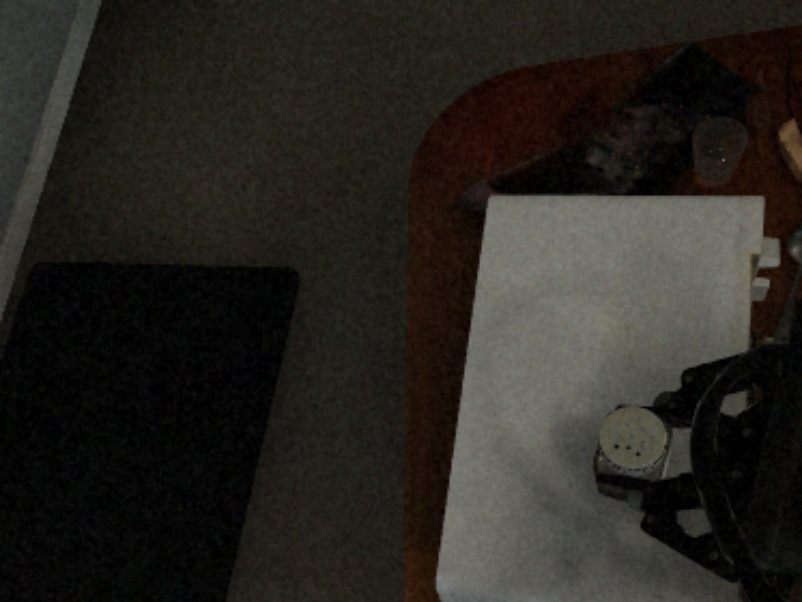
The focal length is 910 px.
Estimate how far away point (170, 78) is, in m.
2.298
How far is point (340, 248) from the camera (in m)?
1.991
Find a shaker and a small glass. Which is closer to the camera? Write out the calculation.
Shaker: pixel (603, 467), depth: about 58.7 cm
Small glass: pixel (727, 145), depth: about 95.3 cm
Depths: 58.7 < 95.3
Closer to the camera: shaker
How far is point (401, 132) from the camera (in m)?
2.049
